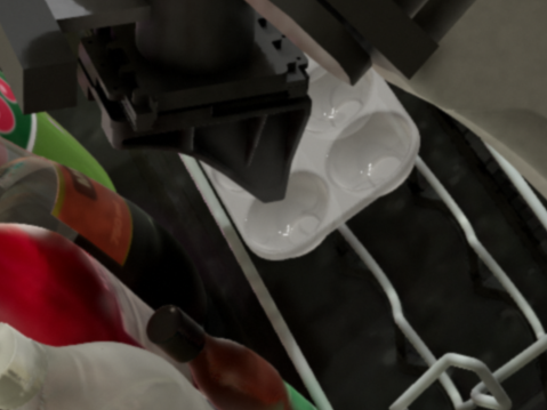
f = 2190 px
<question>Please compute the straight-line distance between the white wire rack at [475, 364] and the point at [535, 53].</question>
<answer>27.9 cm.</answer>
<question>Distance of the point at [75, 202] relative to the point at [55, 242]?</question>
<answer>8.8 cm.</answer>
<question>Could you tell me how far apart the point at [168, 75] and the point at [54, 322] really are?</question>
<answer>13.7 cm.</answer>
